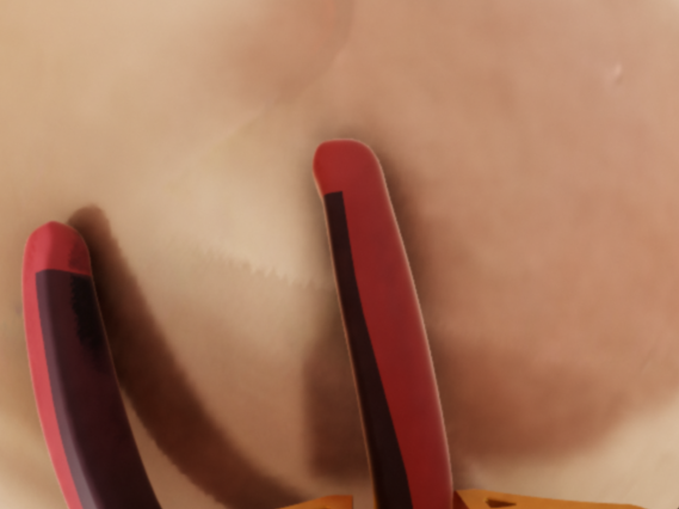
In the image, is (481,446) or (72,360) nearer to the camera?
(72,360)

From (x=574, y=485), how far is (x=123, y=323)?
5.12 inches

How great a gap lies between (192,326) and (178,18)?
0.218 feet

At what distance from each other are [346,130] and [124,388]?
7.8cm

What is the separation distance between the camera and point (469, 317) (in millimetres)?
86

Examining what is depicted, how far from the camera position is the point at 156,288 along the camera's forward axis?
8.4 cm

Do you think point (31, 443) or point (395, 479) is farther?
point (31, 443)

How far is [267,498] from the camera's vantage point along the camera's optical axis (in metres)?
0.093

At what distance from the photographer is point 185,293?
8.4 cm

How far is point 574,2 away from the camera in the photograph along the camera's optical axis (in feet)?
0.245

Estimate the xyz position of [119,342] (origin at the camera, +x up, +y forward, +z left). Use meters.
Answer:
(-0.020, 0.086, 0.051)

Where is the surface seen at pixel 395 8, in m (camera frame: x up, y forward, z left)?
(0.051, 0.075, -0.011)

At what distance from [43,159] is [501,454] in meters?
0.133

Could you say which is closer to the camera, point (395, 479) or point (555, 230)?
point (395, 479)

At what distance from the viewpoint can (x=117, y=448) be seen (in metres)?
0.068

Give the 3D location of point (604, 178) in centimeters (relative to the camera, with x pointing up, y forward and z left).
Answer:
(1.8, 8.2, -6.1)

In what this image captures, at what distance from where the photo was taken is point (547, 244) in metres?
0.084

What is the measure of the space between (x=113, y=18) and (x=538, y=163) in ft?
0.328

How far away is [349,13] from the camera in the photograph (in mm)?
75

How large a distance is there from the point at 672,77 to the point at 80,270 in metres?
0.150

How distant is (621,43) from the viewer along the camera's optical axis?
76 mm
